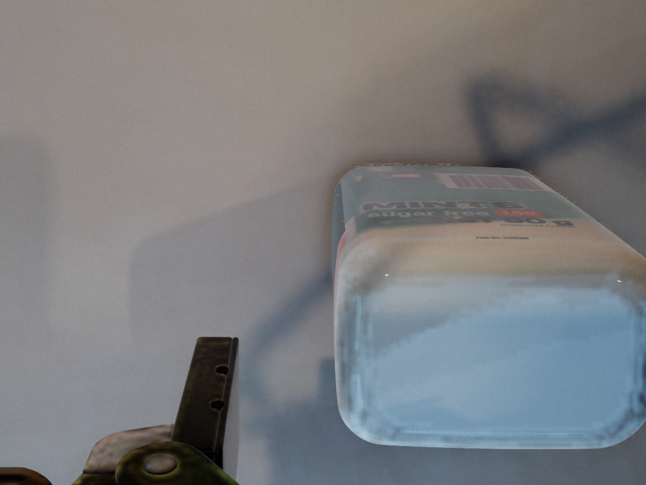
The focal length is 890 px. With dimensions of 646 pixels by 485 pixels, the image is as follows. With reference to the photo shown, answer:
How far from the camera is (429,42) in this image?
0.785 feet

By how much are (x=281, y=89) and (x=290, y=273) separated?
52 mm

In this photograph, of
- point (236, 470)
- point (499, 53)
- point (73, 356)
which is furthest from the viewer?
point (73, 356)

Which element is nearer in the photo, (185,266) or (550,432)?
(550,432)

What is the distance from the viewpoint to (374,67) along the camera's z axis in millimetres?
241

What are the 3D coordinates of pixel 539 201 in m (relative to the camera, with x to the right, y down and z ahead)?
(0.047, -0.009, 0.197)

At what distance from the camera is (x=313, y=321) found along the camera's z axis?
0.848 feet

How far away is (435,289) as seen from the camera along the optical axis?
0.156 m

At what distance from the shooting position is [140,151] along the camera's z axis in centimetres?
24.6

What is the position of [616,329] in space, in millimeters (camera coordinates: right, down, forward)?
(51, 15, 158)

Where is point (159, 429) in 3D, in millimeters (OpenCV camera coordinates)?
(-24, 27, 129)

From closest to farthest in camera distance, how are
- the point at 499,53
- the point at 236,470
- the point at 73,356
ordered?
the point at 236,470, the point at 499,53, the point at 73,356

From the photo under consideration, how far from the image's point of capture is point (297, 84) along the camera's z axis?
0.242m

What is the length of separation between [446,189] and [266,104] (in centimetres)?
6.2

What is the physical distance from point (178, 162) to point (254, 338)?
5.6 cm

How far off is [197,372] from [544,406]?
6.4cm

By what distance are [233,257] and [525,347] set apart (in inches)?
4.48

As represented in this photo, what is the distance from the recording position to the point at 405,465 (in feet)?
0.886

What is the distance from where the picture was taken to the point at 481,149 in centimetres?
24.6

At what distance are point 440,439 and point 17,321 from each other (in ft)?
0.478

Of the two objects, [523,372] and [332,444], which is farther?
[332,444]

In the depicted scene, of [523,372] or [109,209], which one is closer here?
[523,372]

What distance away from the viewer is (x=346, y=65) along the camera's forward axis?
24.1cm
